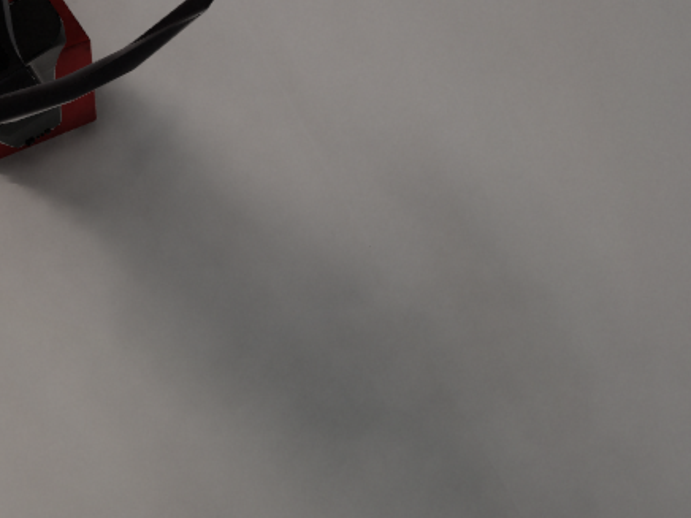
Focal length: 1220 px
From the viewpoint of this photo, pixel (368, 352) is 458 mm away.
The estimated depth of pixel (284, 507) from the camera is 422 mm.
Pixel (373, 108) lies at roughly 520 mm from the camera.
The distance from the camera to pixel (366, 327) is 464 mm.
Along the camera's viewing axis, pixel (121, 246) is 467 mm out.
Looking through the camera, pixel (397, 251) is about 484 mm away.
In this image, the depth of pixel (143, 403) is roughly 435 mm.
